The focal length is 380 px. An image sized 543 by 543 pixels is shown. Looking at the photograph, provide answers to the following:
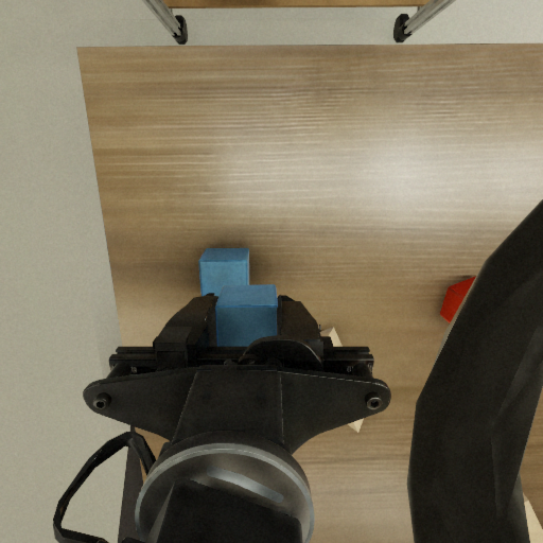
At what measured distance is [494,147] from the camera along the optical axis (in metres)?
0.238

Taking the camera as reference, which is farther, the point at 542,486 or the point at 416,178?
the point at 542,486

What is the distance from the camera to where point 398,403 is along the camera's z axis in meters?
0.297

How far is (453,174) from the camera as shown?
0.243m

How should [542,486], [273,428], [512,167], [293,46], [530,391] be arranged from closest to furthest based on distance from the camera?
[530,391]
[273,428]
[293,46]
[512,167]
[542,486]

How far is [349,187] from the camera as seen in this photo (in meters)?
0.244

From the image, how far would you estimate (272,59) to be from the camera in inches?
8.70

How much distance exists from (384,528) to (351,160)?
1.055 ft

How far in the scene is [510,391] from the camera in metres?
0.018

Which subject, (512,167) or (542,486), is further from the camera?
(542,486)

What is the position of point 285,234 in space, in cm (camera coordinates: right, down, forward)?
(1.0, -2.5, 25.4)

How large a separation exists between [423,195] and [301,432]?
7.06 inches

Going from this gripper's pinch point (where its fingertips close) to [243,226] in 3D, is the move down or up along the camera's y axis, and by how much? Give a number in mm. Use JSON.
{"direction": "up", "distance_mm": 53}

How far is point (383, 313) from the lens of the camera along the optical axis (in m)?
0.273

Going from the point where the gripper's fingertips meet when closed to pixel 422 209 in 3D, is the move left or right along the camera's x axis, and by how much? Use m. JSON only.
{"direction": "right", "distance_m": 0.111}

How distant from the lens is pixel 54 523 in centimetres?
8.9

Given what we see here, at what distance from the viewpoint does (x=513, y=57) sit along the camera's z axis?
0.222 metres

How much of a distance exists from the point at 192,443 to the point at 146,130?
20.4cm

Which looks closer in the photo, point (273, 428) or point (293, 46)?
point (273, 428)

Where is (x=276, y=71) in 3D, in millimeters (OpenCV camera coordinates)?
(3, -118, 223)

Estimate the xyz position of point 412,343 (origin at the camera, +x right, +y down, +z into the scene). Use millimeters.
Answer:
(105, 53, 281)

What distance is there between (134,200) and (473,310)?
25.1 centimetres

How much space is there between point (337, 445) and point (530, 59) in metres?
0.298

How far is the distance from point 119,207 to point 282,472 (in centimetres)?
21.2

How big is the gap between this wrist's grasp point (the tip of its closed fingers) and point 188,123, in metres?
0.126

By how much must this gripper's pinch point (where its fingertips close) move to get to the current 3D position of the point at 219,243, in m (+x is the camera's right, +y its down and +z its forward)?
(-0.024, -0.042, 0.064)

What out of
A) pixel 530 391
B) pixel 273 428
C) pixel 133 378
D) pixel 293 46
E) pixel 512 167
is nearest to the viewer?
pixel 530 391
